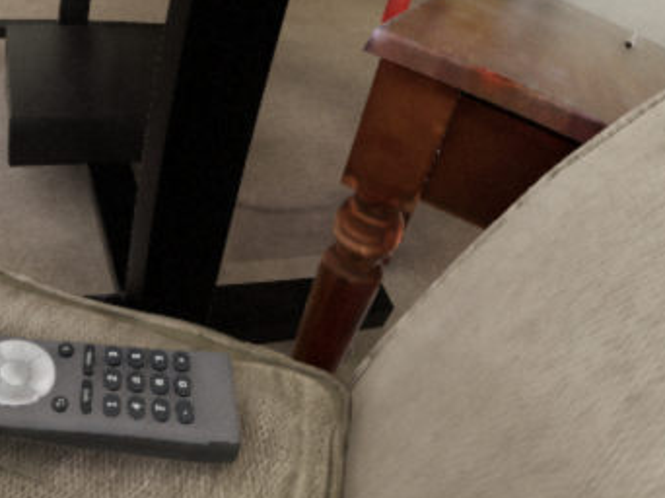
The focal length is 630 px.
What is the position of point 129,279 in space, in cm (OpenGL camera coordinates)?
(-23.6, -3.6, -70.5)

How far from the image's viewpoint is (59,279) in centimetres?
90.6

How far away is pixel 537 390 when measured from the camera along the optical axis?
0.553 feet

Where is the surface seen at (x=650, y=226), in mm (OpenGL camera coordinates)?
(91, 6, -165)

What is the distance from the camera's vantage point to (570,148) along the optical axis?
37.4 cm

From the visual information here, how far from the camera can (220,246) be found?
67.8 cm

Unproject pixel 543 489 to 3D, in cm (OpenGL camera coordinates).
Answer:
(5.3, -6.1, -14.4)

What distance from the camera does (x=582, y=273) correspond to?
18.1 centimetres

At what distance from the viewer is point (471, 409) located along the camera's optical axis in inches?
7.74

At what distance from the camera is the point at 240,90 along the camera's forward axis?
1.852ft

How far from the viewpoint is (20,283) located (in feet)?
1.043

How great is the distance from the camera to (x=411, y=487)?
0.687 ft
